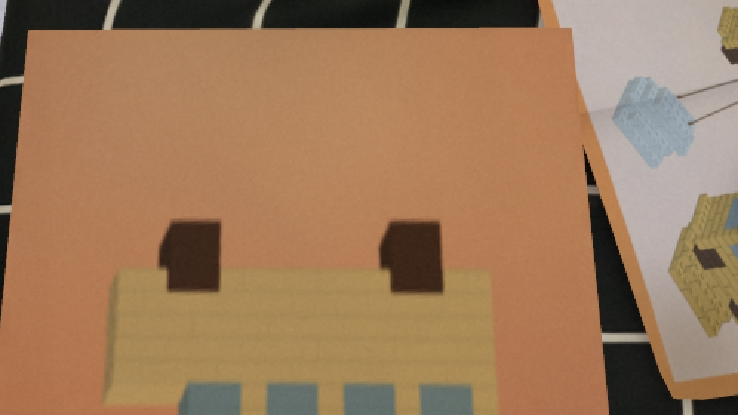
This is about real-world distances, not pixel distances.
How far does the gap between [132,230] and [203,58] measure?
26 millimetres

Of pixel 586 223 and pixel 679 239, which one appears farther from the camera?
pixel 679 239

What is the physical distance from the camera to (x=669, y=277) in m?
0.23

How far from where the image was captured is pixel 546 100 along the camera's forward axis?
0.373 feet

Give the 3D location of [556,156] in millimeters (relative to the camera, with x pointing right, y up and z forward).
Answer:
(25, 7, 111)

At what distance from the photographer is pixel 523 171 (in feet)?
0.36

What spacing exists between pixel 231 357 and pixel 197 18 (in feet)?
0.56

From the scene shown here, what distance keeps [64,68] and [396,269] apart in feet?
0.18

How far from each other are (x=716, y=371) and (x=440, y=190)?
0.15m

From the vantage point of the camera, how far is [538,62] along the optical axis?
0.12 meters

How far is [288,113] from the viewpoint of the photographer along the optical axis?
111mm

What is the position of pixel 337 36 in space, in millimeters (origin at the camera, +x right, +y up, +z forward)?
(-5, 24, 115)

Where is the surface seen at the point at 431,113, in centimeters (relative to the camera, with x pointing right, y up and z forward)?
(0.9, 1.3, 11.2)

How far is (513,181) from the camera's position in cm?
11.0

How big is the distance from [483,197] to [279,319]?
0.03m

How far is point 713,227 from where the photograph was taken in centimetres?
24.0

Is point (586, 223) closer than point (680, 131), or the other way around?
point (586, 223)

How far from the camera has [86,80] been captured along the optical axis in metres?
0.11

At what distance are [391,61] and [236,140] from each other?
0.02 meters

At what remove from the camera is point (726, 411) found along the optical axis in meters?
0.23
